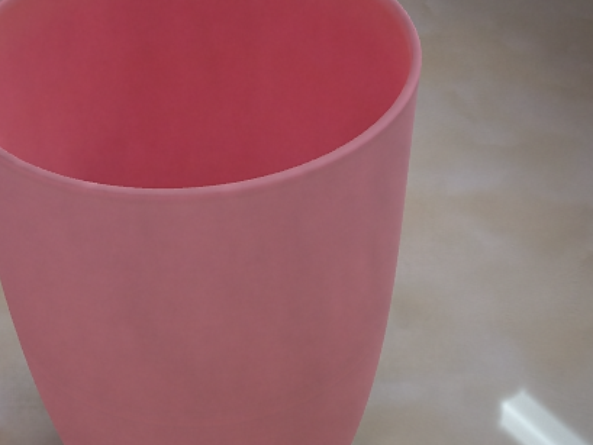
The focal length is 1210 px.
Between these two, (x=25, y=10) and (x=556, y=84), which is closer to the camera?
(x=25, y=10)

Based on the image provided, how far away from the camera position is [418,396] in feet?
0.917

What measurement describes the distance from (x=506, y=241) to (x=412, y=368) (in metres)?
0.053

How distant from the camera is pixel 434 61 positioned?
0.388 metres

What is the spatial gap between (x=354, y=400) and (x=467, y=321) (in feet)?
0.251

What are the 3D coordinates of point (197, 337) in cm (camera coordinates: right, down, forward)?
(-1.6, 1.8, 19.3)

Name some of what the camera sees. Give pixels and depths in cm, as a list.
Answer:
- pink cup (141, 145): 25.7 cm

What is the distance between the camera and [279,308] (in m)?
0.194

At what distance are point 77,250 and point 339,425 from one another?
7.0 centimetres

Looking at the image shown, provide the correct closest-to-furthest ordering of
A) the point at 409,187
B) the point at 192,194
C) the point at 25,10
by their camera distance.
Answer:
the point at 192,194 → the point at 25,10 → the point at 409,187

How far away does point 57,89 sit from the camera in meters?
0.237

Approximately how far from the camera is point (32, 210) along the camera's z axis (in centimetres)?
18.4

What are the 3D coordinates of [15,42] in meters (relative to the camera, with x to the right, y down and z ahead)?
(-0.052, -0.033, 0.222)

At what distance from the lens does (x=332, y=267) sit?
0.195m

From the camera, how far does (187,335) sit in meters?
0.193

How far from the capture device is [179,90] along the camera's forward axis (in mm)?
252

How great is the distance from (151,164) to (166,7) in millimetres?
37

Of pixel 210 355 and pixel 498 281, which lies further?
pixel 498 281
